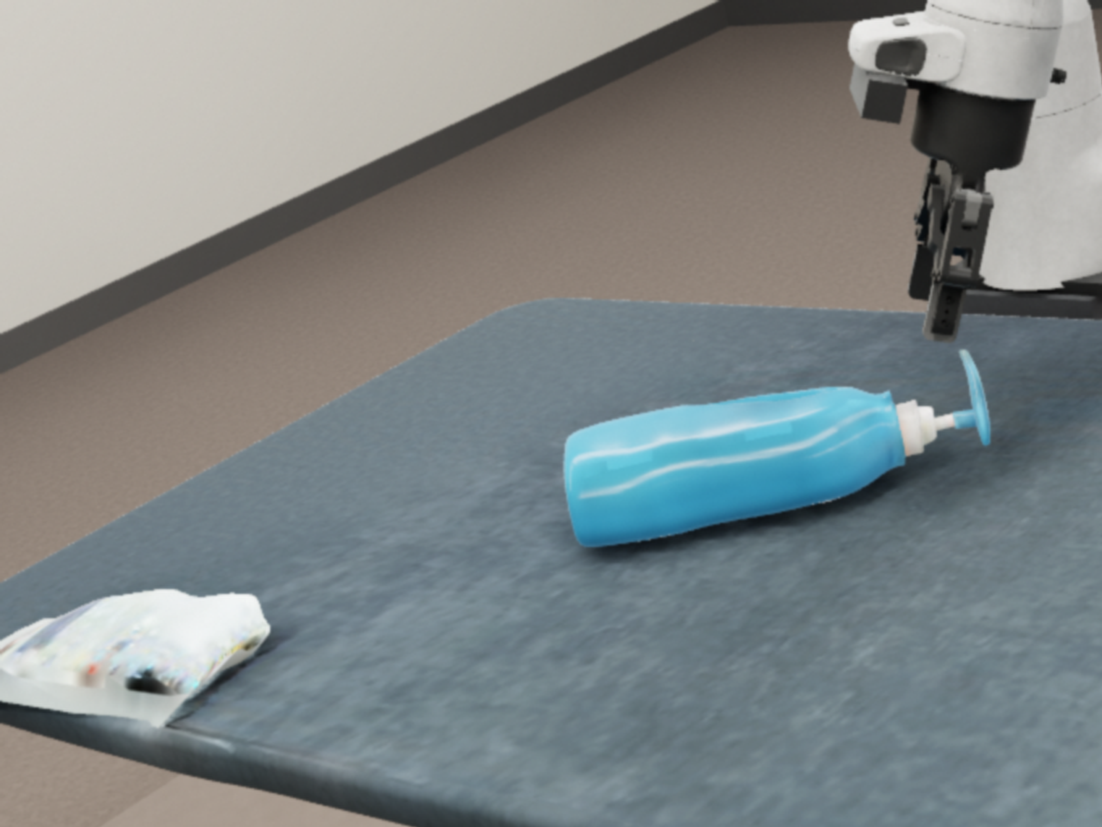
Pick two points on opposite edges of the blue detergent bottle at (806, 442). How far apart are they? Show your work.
Physical span ≈ 29.6 cm
Edge pixels: (566, 493), (987, 404)
Apparent span = sqrt((987 - 566)^2 + (493 - 404)^2) = 430 px
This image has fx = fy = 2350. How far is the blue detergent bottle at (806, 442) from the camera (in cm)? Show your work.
Depth = focal length * physical span / apparent span = 2350 * 29.6 / 430 = 161.8 cm
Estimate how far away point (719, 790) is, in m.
1.303
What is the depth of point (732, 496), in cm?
160.2
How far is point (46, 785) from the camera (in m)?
3.227
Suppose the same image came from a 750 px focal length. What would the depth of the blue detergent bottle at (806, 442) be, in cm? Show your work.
Depth = focal length * physical span / apparent span = 750 * 29.6 / 430 = 51.6 cm
